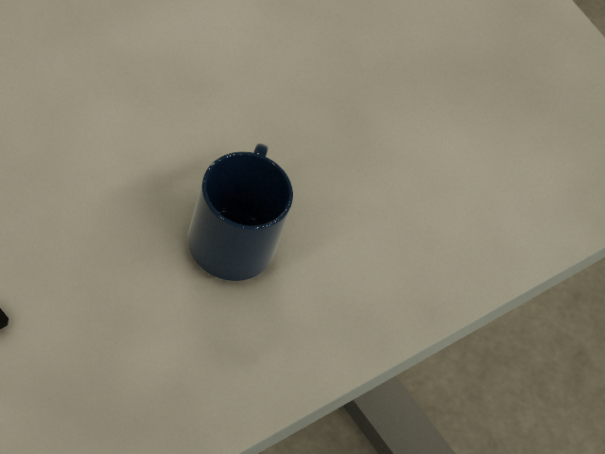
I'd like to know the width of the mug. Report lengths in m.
Around 0.08 m
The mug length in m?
Around 0.13 m
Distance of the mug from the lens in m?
Around 1.87 m
